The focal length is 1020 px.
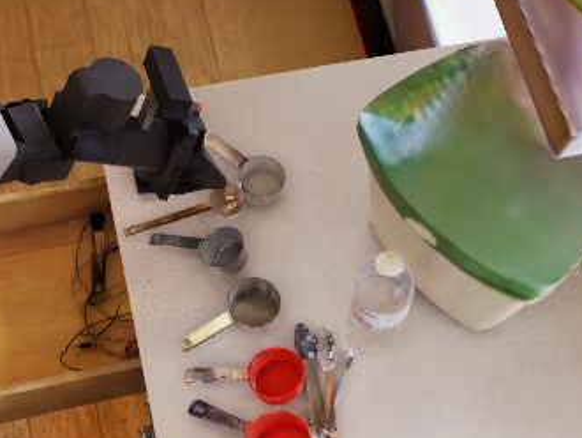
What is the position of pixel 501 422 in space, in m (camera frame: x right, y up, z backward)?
(0.243, -0.234, -1.156)

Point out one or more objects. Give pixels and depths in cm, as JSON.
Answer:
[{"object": "metal measuring spoons", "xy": [318, 347], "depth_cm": 117.5}, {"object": "water bottle", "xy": [387, 309], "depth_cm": 104.8}, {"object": "metal measuring spoon", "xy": [231, 203], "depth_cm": 123.8}]

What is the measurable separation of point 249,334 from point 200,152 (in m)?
0.218

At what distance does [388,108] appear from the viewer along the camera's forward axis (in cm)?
106.9

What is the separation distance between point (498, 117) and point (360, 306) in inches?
9.50

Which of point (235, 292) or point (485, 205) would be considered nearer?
point (485, 205)

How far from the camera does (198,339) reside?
114.9 cm

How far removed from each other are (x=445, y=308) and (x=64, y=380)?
0.462 m

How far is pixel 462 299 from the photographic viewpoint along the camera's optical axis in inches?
44.31

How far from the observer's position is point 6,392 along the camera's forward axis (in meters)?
1.209

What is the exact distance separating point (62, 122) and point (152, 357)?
11.34 inches

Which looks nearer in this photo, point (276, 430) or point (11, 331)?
point (276, 430)

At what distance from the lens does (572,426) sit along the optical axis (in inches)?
45.62

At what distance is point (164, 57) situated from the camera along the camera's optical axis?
1.103 m

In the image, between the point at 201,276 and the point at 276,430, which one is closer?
the point at 276,430

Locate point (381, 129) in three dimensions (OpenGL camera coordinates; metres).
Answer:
(0.094, 0.091, -1.061)

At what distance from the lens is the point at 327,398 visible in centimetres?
114.5

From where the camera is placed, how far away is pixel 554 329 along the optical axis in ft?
3.972
